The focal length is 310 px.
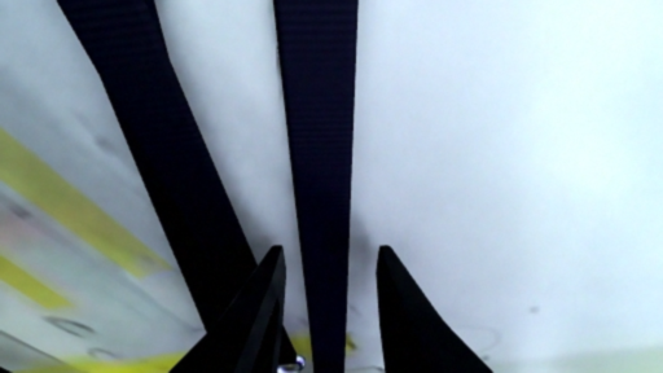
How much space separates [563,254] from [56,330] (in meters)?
0.218

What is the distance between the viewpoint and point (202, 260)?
109 millimetres

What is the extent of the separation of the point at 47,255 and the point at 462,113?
0.145m

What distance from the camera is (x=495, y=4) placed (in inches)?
2.46

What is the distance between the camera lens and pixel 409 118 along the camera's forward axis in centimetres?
7.8

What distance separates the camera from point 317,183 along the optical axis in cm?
8.8

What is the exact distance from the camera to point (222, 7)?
2.47 inches

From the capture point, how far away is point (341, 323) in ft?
0.447

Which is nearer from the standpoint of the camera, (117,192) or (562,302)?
(117,192)

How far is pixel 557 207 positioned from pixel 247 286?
0.094 meters

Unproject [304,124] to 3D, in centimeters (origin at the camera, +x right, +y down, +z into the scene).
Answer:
(-0.6, -1.5, 7.6)

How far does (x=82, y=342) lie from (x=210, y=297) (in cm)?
8.6

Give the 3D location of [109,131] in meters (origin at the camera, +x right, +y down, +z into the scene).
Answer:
(-0.057, -0.014, 0.080)

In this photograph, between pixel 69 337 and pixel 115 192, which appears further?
pixel 69 337

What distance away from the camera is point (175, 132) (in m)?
0.075

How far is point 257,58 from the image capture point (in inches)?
2.72

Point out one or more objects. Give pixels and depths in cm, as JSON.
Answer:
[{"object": "black strap", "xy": [301, 23], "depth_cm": 6.2}]

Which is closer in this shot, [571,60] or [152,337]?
[571,60]
